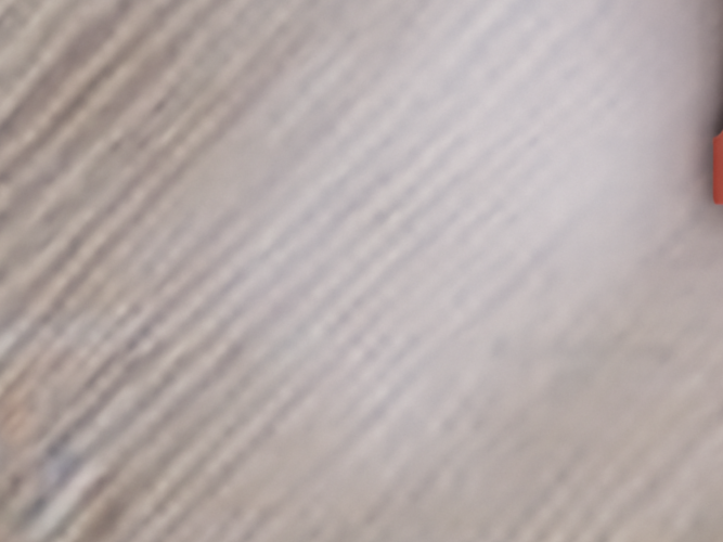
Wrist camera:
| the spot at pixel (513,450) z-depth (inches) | 6 |
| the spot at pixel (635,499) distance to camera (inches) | 6 |
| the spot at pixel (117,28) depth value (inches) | 6 |
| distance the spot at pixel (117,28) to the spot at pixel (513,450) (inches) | 4 |
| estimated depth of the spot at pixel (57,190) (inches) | 6 |
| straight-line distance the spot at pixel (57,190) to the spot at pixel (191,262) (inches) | 1 |
